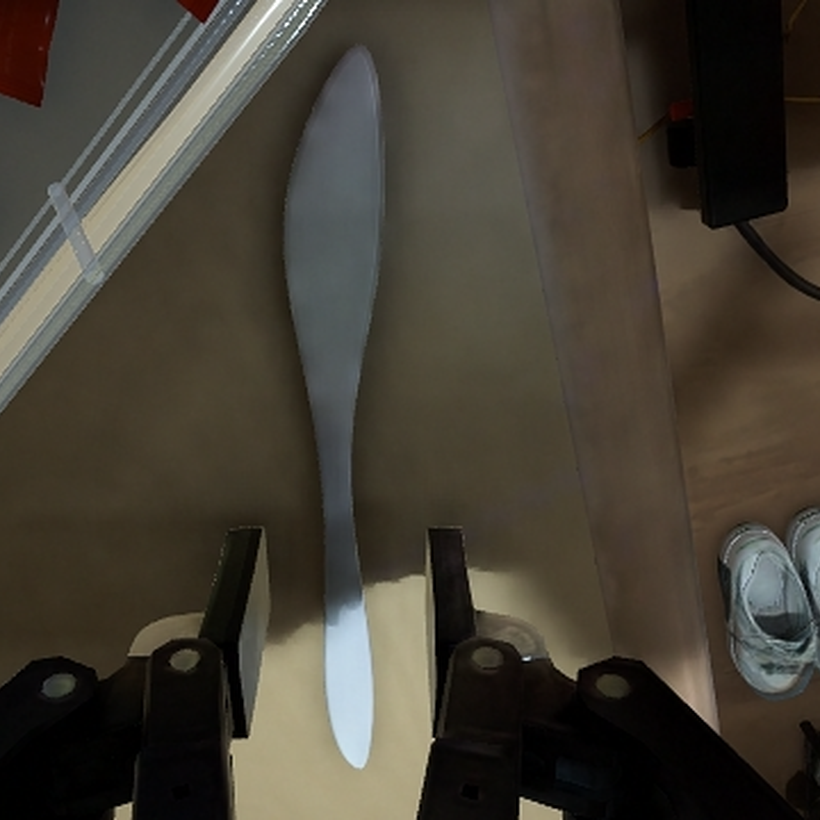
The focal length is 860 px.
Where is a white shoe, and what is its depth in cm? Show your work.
Location: (784, 657)
Opposite edges: (724, 615), (808, 604)
Apparent size = sqrt((808 - 724)^2 + (615 - 604)^2) = 85 px
Actual size ≈ 10.3 cm
Distance from the camera = focal length * actual size / apparent size = 860 * 10.3 / 85 = 104.2 cm
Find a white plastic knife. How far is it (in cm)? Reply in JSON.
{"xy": [349, 105], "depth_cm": 15.2}
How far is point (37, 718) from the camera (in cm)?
12.4
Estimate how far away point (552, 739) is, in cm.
13.0
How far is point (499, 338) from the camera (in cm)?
17.3
